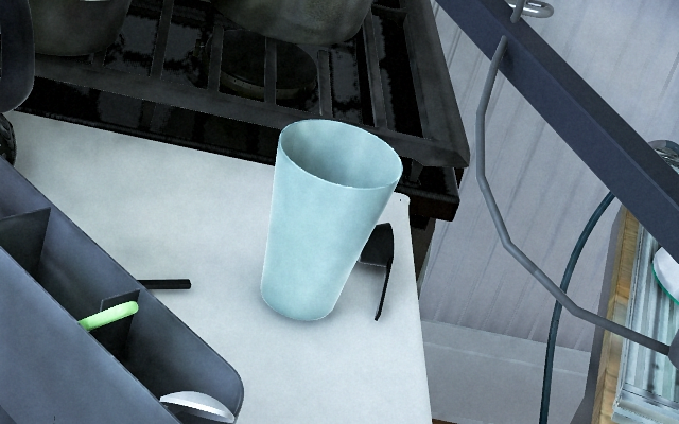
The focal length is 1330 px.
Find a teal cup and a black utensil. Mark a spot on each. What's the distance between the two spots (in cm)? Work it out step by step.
Teal cup: pixel (311, 217), depth ≈ 90.9 cm
Black utensil: pixel (384, 250), depth ≈ 103.7 cm
Offset in the image plane ≈ 6.0 cm
Depth offset = 103.7 − 90.9 = 12.8 cm
Distance = √(offset in the image plane² + depth offset²) = √(6.0² + 12.8²) = 14.1 cm
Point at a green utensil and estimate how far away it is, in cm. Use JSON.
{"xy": [96, 319], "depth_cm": 64.6}
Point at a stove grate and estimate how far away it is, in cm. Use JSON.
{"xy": [442, 113], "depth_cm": 123.1}
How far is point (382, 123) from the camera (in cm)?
118.2
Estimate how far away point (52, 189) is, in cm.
102.8
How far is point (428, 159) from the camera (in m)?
1.17
